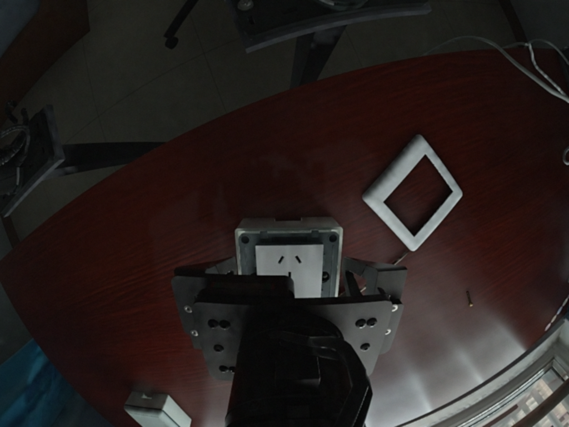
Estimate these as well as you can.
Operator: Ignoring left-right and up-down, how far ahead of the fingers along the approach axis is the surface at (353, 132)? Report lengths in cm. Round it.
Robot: The gripper's remaining advance to be level with the surface at (353, 132) is 3 cm.
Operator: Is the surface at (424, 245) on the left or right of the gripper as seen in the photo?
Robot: For alignment with the surface at (424, 245), the direction of travel is right.
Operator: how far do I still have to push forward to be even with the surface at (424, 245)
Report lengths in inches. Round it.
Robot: Moving straight along its axis, the tool tip reaches the level of the surface at (424, 245) after 1 in.
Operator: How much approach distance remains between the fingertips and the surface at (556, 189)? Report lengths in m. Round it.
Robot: Depth-wise, along the approach, the surface at (556, 189) lies in front of the fingers by 0.04 m.
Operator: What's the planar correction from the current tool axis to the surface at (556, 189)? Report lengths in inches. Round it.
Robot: To center the surface at (556, 189) on the tool axis, the gripper moves 17 in right and 3 in up.
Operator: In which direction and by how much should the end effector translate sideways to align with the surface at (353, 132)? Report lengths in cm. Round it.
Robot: The left/right displacement of the surface at (353, 132) relative to the tool tip is 6 cm right.
